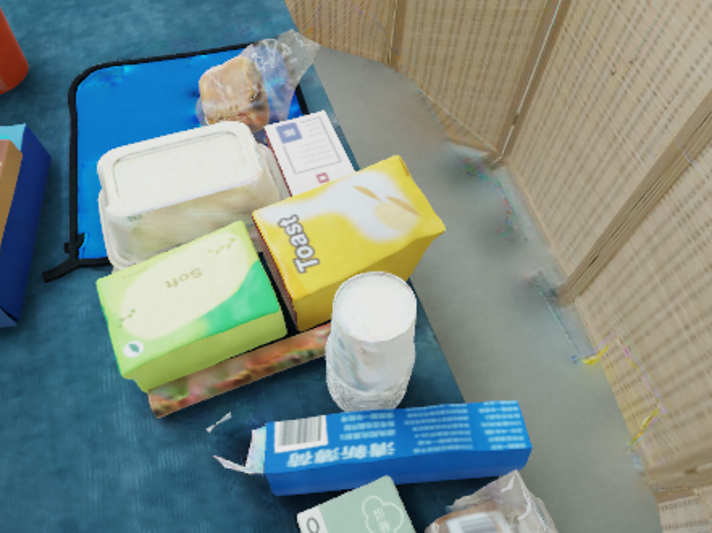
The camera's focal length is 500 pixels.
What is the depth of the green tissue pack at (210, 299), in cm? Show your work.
Actual size ≈ 13.1 cm
Endpoints: (111, 341), (267, 276)
Size in the image = √((267 - 111)² + (341 - 276)²) = 169 px
Distance from the camera = focal length · actual size / size in the image = 500 · 13.1 / 169 = 38.8 cm
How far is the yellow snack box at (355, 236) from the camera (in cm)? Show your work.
Actual size ≈ 15.4 cm
Endpoints: (271, 274), (429, 204)
Size in the image = √((429 - 271)² + (274 - 204)²) = 173 px
Distance from the camera = focal length · actual size / size in the image = 500 · 15.4 / 173 = 44.5 cm
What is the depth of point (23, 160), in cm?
50.9
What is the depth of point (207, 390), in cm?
42.3
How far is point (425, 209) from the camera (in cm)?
44.4
